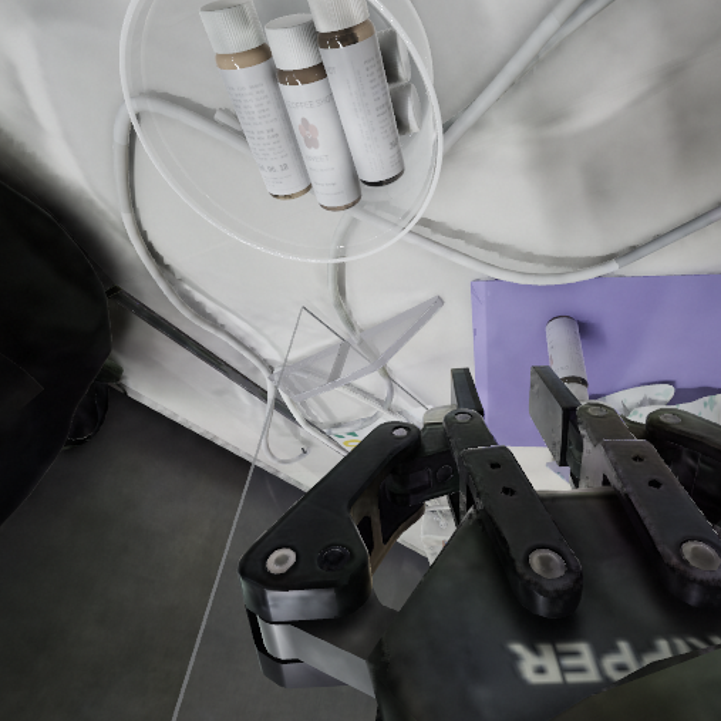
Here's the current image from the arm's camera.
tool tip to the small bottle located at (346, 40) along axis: 41mm.
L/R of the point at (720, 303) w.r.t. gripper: Right.
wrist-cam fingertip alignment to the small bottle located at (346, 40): 58mm to the left, 127mm up.
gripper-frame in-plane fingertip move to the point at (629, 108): 76mm to the right, 112mm up.
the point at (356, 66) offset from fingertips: 55mm to the left, 120mm up, 45mm forward.
